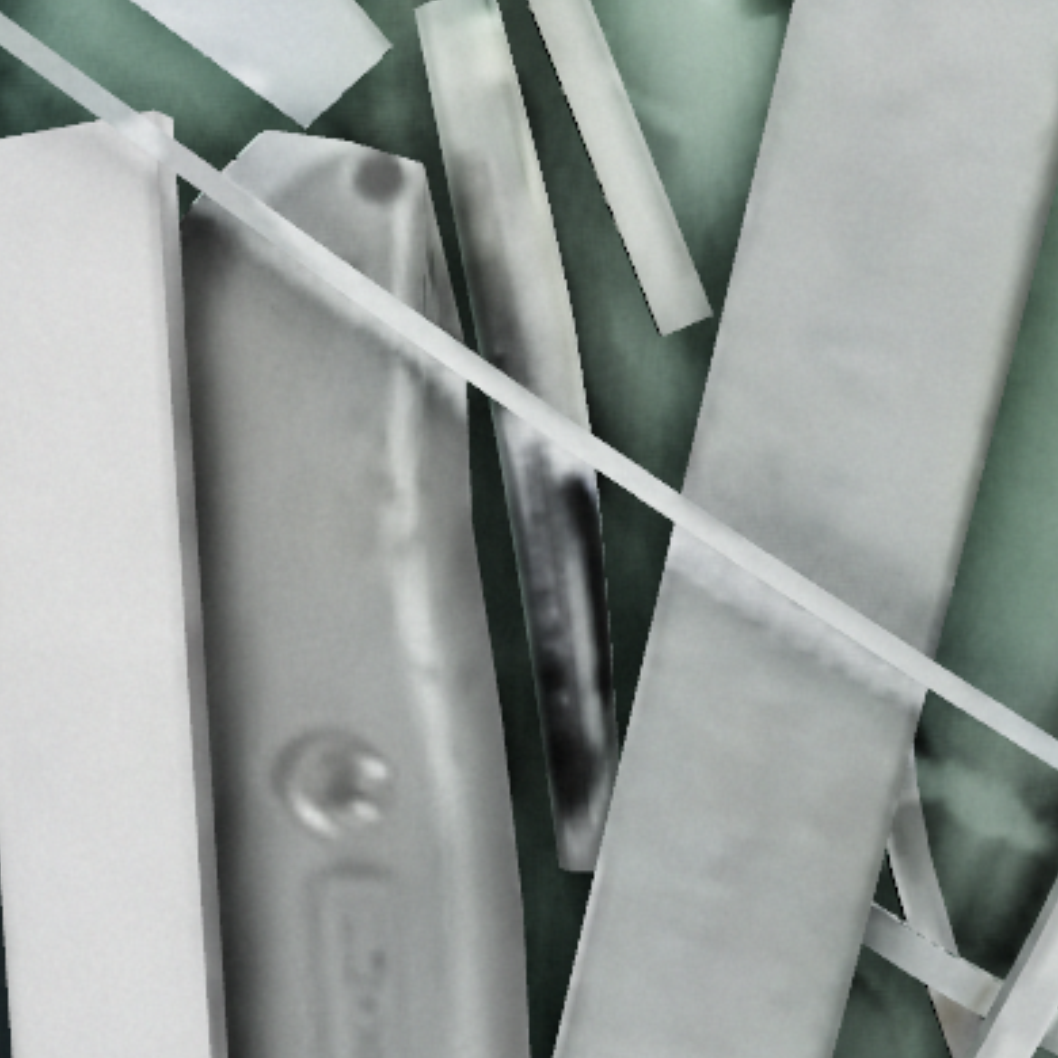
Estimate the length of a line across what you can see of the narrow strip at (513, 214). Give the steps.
Actual span ≈ 1.1 cm
Edge pixels: (456, 225), (550, 208)
Span in pixels = √((550 - 456)² + (225 - 208)²) = 96 px
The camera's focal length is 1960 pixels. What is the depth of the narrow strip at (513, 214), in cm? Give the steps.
Distance from the camera = focal length × actual span / span in pixels = 1960 × 1.1 / 96 = 22.5 cm
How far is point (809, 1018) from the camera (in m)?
0.224
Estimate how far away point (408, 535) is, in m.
0.217
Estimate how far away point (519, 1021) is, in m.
0.224
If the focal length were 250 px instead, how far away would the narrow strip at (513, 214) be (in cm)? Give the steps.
Distance from the camera = focal length × actual span / span in pixels = 250 × 1.1 / 96 = 2.9 cm
